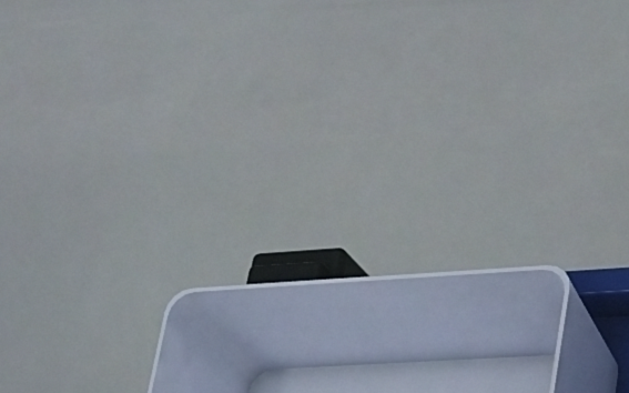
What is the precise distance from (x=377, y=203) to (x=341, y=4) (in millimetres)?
207

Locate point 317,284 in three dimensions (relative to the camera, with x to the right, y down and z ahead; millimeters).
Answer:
(1, 39, 1421)

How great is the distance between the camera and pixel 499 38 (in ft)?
8.569

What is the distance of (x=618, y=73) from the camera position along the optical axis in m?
2.540

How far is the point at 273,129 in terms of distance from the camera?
8.775 feet

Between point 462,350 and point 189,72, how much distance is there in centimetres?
132.5

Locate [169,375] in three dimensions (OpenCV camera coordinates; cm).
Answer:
(-6.5, 8.1, 144.7)

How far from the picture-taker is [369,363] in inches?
58.07

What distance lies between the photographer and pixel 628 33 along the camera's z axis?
2555mm

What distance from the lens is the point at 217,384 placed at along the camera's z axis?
1.479m

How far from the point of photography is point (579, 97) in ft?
8.354

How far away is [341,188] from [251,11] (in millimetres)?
218

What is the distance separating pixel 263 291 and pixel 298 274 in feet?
0.170

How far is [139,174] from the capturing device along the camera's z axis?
2.718 meters

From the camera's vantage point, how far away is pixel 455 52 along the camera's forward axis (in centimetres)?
262.6

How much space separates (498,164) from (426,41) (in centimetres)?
14.9

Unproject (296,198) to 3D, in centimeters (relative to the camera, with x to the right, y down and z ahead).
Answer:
(-1.4, 0.1, 262.8)

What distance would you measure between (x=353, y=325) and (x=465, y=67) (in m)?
1.182
